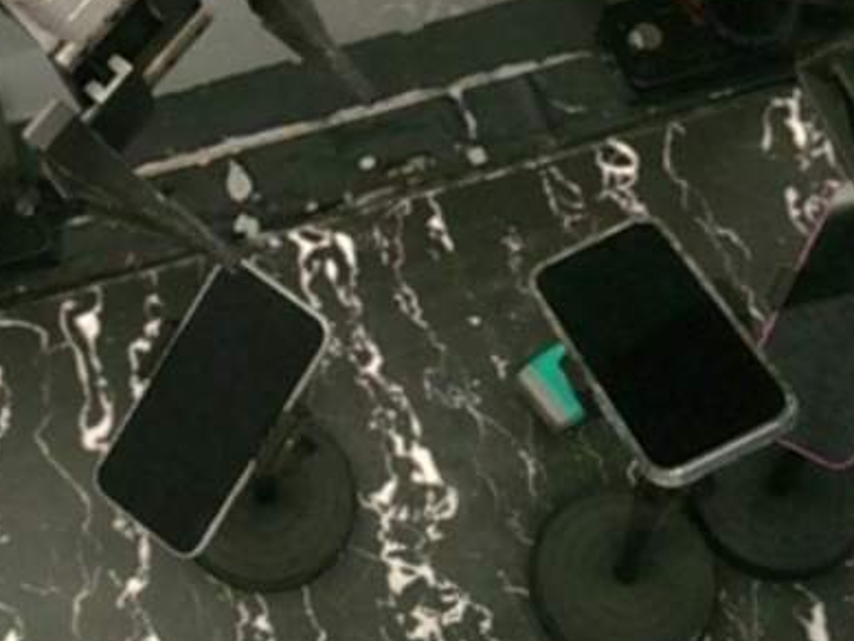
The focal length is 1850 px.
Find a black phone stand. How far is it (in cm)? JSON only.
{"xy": [297, 464], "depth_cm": 100.5}
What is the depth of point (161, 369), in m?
0.96
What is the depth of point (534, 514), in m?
1.14
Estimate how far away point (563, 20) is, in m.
1.32
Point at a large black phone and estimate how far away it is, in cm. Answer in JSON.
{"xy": [631, 317], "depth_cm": 89.5}
